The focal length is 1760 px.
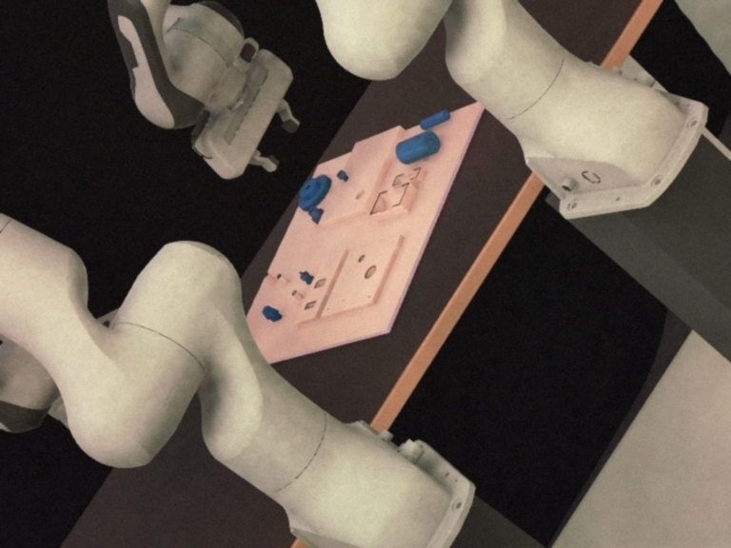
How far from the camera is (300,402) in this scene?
186.9 cm

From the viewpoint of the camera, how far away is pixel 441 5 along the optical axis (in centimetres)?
189.7

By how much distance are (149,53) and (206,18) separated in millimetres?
136

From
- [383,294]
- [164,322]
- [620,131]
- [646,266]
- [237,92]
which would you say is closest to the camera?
[164,322]

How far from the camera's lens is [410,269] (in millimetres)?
2252

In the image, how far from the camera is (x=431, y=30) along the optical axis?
190.4 cm

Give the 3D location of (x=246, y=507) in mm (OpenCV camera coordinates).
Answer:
(-151, 295, 2217)

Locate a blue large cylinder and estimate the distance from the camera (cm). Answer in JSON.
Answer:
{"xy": [409, 153], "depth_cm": 240.5}

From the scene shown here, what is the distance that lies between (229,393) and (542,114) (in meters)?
0.47

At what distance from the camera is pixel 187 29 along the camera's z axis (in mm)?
2341

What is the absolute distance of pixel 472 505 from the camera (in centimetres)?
194.1

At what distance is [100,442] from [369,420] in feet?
1.49

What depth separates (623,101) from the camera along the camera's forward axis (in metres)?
1.95

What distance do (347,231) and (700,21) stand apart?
1150 mm

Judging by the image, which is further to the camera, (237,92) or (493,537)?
(237,92)

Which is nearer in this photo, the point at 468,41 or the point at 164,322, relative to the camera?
the point at 164,322

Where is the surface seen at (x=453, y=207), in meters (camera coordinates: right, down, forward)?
(0.114, -0.086, 2.281)

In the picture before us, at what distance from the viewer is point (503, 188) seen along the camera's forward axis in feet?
7.25
